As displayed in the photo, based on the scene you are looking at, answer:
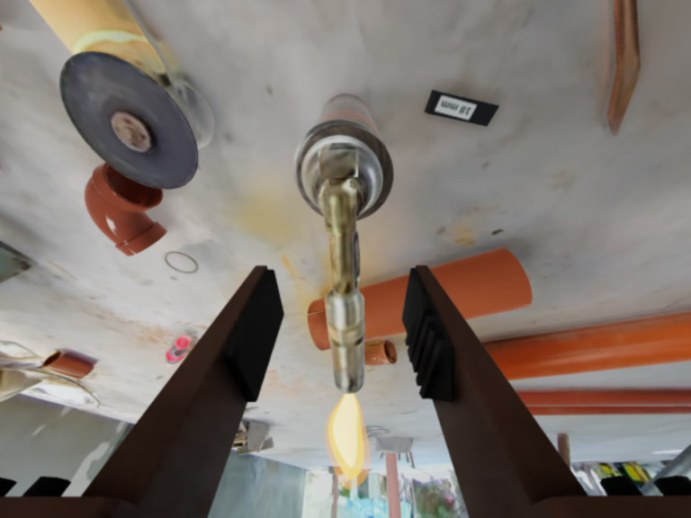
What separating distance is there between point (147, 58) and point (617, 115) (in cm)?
50.3

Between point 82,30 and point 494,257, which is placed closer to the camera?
point 82,30

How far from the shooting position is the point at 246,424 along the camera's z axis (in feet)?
4.389

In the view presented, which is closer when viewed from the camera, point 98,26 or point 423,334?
point 423,334

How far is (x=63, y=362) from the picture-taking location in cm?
68.1

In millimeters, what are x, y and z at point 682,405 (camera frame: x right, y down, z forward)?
(1431, 621, 902)

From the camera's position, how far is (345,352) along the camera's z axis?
0.133 m

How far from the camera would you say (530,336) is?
0.597 m

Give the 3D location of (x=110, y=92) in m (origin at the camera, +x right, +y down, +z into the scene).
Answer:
(-0.190, -0.135, 0.171)

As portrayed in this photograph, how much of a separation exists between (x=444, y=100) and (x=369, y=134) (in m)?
0.180

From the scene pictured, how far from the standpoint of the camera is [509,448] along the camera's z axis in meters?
0.036

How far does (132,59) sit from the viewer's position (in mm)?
183

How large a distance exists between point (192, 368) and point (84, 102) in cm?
27.1

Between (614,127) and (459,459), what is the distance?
422mm

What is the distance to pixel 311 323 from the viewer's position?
0.424 m

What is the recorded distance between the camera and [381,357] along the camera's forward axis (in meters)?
0.616

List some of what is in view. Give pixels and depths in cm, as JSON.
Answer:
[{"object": "orange pipe elbow", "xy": [112, 193], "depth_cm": 25.8}, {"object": "yellow angle grinder", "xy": [117, 66], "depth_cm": 16.1}, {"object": "thin orange pipe", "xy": [674, 396], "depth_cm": 90.6}, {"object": "blowtorch", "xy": [324, 175], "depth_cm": 9.4}, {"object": "long orange pipe", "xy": [508, 353], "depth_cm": 57.7}, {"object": "small black block", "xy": [480, 112], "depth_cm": 24.3}]

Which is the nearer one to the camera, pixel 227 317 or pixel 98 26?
pixel 227 317
